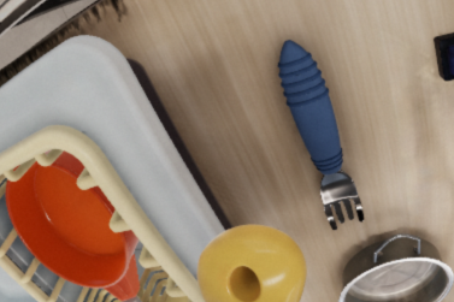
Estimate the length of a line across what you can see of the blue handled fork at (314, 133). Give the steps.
Physical size: about 2.1 cm
Opposite edges: (302, 138), (336, 127)
Apparent size = sqrt((336 - 302)^2 + (138 - 127)^2) = 36 px
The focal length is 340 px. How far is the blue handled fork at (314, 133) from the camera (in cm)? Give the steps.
Distance = focal length * physical size / apparent size = 340 * 2.1 / 36 = 19.8 cm
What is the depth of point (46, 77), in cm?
10.3
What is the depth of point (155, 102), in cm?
17.9
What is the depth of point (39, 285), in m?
0.190
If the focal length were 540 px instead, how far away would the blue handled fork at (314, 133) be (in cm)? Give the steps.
Distance = focal length * physical size / apparent size = 540 * 2.1 / 36 = 31.5 cm
